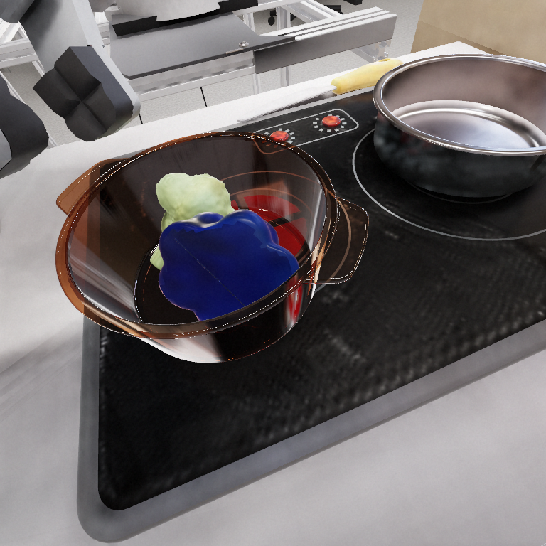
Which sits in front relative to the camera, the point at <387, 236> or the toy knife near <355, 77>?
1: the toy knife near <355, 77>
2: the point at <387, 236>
2
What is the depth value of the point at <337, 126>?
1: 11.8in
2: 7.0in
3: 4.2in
2
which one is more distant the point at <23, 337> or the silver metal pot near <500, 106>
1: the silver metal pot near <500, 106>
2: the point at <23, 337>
1
